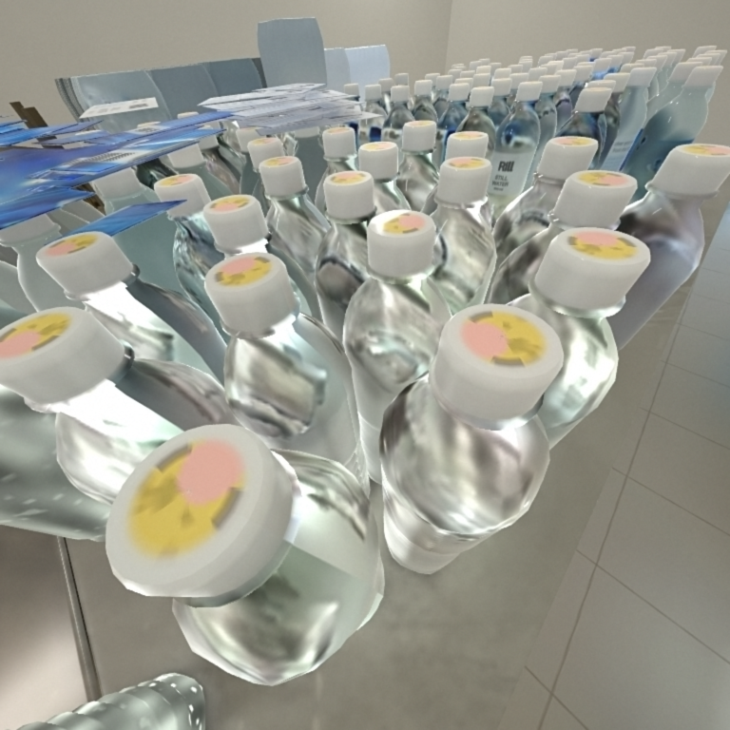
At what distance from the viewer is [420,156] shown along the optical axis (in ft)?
0.778

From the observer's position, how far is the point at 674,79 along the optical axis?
1.280 ft

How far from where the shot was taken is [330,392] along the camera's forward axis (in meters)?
0.121

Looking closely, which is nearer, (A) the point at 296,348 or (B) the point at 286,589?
(B) the point at 286,589

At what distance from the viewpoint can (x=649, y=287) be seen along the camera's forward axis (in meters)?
0.167

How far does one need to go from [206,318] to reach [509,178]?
1.522 feet

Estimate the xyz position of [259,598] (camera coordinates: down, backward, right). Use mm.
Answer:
(50, -59, -23)

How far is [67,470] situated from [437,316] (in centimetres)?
15.2

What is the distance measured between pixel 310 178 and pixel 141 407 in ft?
1.049

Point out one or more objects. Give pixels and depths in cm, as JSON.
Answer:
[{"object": "unlabelled bottle", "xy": [223, 501], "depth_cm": 4.6}]

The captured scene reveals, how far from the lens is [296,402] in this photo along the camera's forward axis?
111 millimetres

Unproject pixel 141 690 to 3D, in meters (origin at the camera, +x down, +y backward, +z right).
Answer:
(0.193, -0.163, -0.132)

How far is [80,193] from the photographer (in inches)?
6.34

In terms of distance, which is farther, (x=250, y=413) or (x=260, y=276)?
(x=250, y=413)

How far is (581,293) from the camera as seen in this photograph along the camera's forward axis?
3.53 inches

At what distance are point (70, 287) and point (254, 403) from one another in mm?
95

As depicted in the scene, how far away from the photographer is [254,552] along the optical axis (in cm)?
4.7

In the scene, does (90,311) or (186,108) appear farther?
(186,108)
